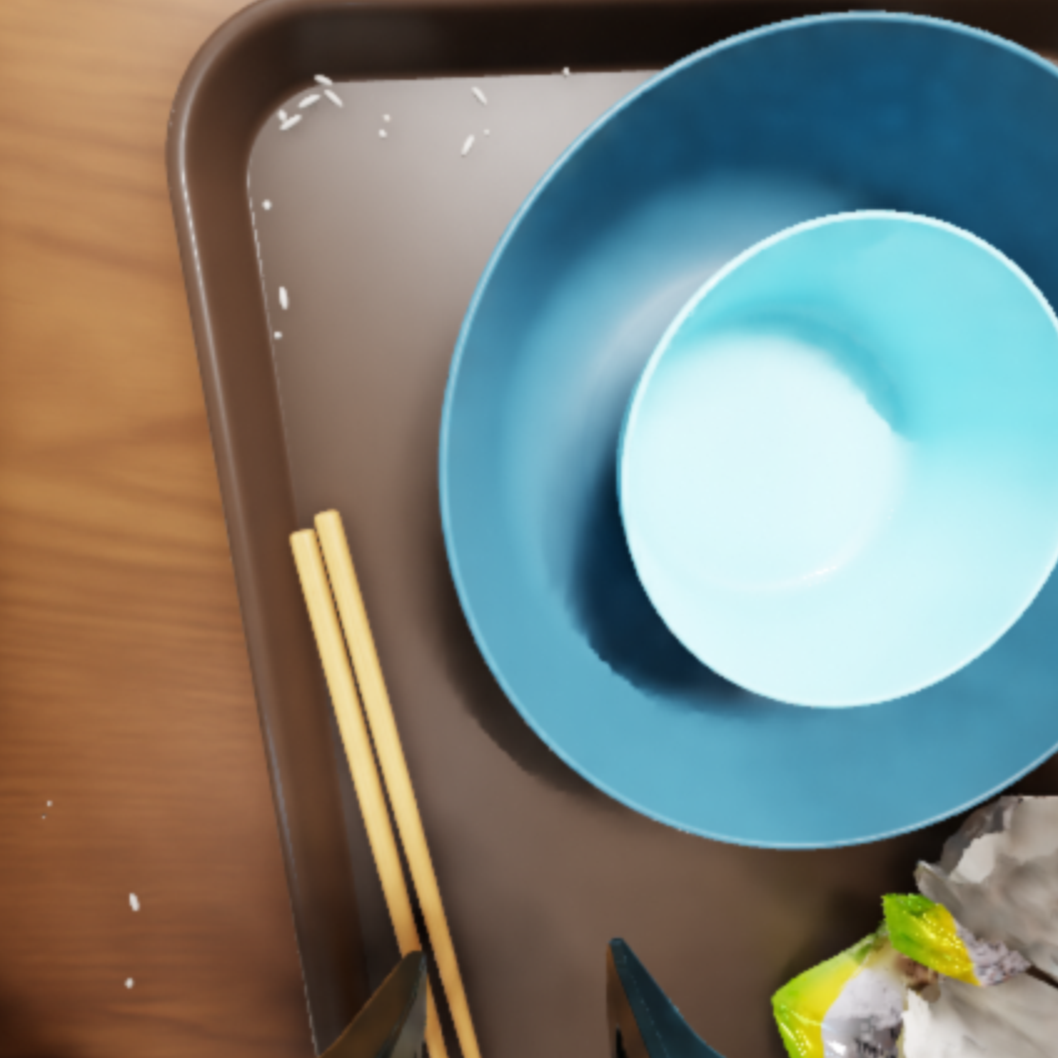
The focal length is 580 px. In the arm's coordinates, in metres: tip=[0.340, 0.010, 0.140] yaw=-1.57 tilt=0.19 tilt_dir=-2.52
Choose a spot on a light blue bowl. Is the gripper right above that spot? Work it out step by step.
Light blue bowl: pixel (807, 412)
Going straight down, the gripper lands at: (493, 709)
Offset right in the image ≈ 0.099 m
Offset up in the image ≈ 0.097 m
Image right, in the arm's axes = (cos(yaw), sin(yaw)) = (cos(-1.57), sin(-1.57)) = (0.001, -1.000)
Image up, in the arm's axes = (-sin(yaw), cos(yaw)) = (1.000, 0.001)
Move = offset right × image right + offset up × image up = 0.099 × (0.001, -1.000) + 0.097 × (1.000, 0.001) = (0.097, -0.099) m
New position = tip + move = (0.340, 0.010) + (0.097, -0.099) = (0.437, -0.089) m
Distance to move = √(0.097² + (-0.099)²) = 0.139 m
Lined up (within 0.02 m)? 0.139 ≥ 0.02, so no
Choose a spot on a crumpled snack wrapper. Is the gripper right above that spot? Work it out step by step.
Crumpled snack wrapper: pixel (824, 1006)
Going straight down, the gripper lands at: (493, 709)
Offset right in the image ≈ 0.119 m
Offset up in the image ≈ -0.117 m
Image right, in the arm's axes = (cos(yaw), sin(yaw)) = (cos(-1.57), sin(-1.57)) = (0.001, -1.000)
Image up, in the arm's axes = (-sin(yaw), cos(yaw)) = (1.000, 0.001)
Move = offset right × image right + offset up × image up = 0.119 × (0.001, -1.000) + (-0.117) × (1.000, 0.001) = (-0.117, -0.119) m
New position = tip + move = (0.340, 0.010) + (-0.117, -0.119) = (0.223, -0.109) m
Distance to move = √((-0.117)² + (-0.119)²) = 0.167 m
Lined up (within 0.02 m)? 0.167 ≥ 0.02, so no
